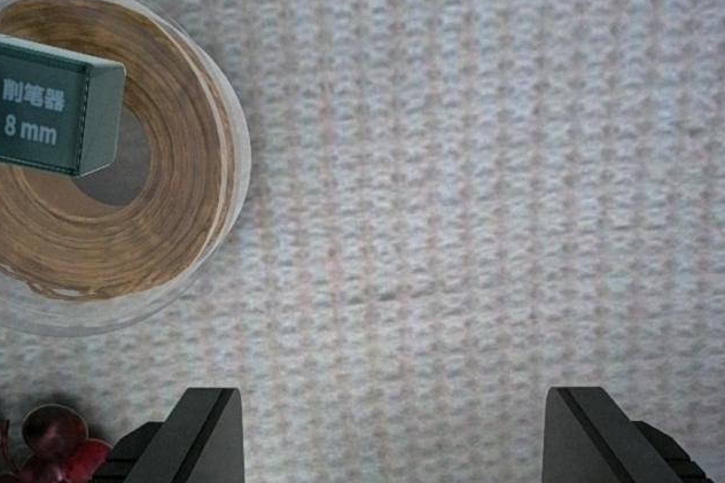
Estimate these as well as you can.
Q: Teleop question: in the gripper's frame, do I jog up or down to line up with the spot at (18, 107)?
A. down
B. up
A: B.
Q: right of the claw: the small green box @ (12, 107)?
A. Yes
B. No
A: B.
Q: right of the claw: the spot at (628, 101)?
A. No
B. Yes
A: B.
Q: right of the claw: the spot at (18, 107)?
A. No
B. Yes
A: A.
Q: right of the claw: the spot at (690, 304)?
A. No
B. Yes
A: B.
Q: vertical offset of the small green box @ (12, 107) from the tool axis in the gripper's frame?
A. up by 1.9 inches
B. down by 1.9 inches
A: A.
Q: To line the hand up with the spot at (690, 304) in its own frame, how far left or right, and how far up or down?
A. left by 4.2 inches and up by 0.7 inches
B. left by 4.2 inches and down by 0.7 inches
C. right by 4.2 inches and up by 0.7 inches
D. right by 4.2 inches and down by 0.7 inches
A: D.
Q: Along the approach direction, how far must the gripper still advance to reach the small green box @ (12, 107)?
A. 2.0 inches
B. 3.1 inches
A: A.
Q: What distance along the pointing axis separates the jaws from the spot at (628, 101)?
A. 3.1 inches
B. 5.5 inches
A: B.
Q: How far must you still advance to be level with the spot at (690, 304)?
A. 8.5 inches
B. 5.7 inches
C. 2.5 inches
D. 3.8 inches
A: B.
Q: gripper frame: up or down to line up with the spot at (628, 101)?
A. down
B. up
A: B.
